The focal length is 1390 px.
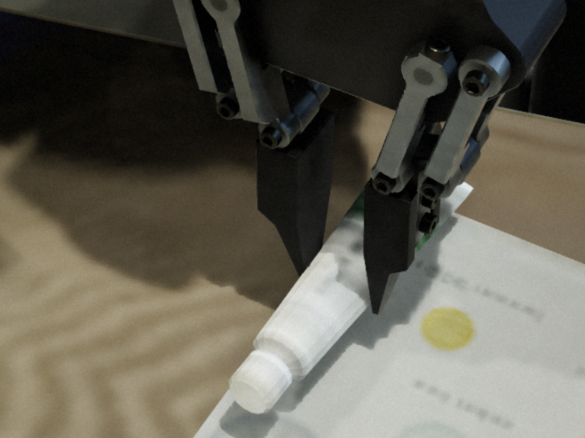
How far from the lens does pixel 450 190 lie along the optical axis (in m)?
0.332

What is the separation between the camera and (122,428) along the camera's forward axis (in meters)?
0.398

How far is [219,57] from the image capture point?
338 mm

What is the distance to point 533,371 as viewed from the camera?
40.9 cm

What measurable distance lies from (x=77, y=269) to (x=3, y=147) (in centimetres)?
6.3

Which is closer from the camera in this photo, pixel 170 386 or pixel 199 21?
pixel 199 21

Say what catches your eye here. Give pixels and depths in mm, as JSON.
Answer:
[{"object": "thin tube", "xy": [345, 298], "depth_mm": 386}]

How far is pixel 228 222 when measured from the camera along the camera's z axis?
0.451m

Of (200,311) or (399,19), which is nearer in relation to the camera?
(399,19)

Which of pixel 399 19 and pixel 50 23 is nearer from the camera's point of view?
pixel 399 19

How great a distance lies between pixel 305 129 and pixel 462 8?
80 mm

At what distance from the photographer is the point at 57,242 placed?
0.446m

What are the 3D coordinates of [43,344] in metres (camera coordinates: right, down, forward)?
(-0.075, 0.038, 0.418)

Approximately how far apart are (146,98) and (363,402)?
14.9 centimetres

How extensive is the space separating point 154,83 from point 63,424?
0.146 m

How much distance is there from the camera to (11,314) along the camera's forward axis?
1.399 feet

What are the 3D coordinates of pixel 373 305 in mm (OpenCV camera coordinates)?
(23, 24, 390)

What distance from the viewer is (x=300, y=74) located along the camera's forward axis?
0.330 metres
